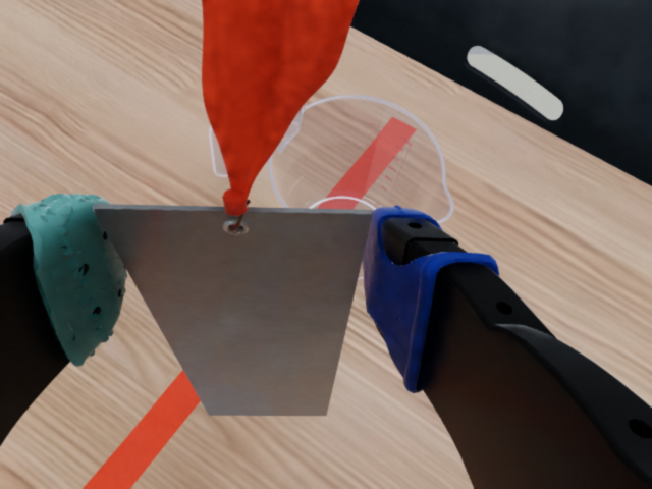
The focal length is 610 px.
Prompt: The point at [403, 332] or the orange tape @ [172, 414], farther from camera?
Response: The orange tape @ [172, 414].

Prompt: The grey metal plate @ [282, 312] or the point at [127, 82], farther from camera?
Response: The point at [127, 82].

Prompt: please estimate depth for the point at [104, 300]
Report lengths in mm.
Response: 110mm.

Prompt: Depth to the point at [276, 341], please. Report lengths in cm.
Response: 14.8cm.

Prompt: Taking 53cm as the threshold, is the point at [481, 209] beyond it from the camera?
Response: No.

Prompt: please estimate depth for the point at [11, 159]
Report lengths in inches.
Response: 16.0in.

